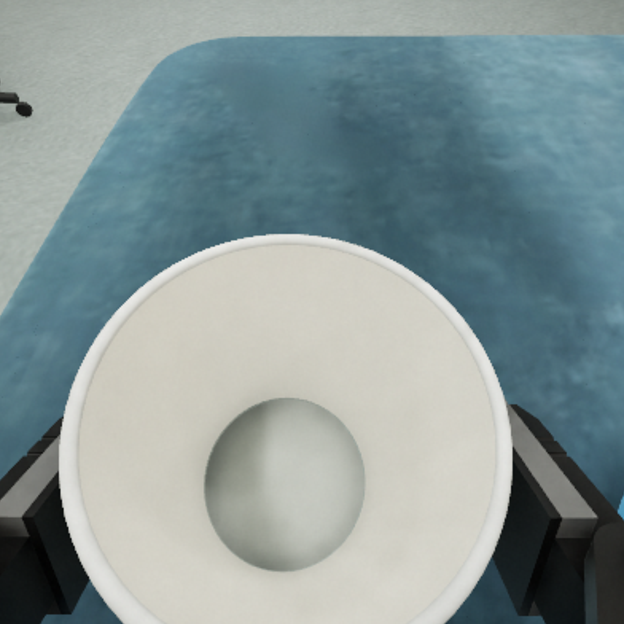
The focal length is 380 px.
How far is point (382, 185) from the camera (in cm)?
21.8
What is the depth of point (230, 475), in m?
0.13
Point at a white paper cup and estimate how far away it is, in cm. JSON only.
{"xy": [247, 546], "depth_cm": 11.5}
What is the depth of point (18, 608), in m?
0.05
